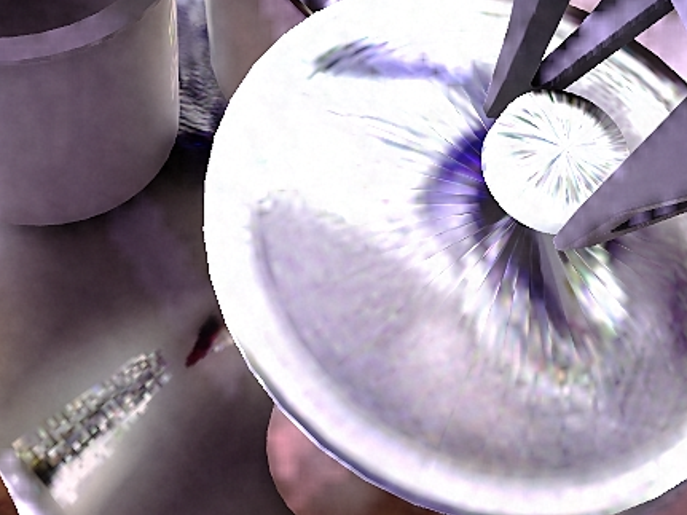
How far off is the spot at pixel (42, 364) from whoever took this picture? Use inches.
21.4
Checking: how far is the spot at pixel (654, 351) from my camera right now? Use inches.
10.1
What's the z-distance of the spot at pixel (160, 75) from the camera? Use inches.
20.3
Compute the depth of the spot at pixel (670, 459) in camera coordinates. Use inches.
9.8
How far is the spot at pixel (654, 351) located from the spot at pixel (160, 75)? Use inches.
13.6
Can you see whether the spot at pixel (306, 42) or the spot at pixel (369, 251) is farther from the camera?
spot at pixel (306, 42)
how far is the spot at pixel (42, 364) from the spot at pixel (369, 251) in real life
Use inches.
13.7
